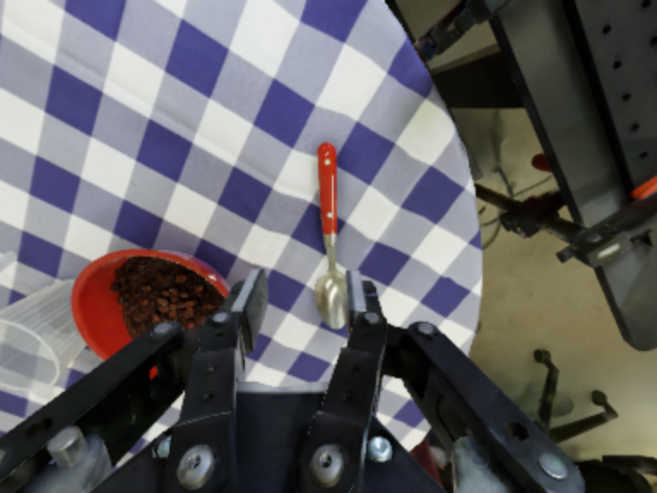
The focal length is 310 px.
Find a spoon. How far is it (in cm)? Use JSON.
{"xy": [329, 312], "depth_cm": 34.0}
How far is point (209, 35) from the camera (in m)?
0.250
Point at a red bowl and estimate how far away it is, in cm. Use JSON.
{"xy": [106, 336], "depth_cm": 32.2}
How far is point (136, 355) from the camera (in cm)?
9.7
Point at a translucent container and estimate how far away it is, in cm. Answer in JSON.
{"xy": [48, 329], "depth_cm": 27.9}
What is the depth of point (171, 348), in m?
0.104
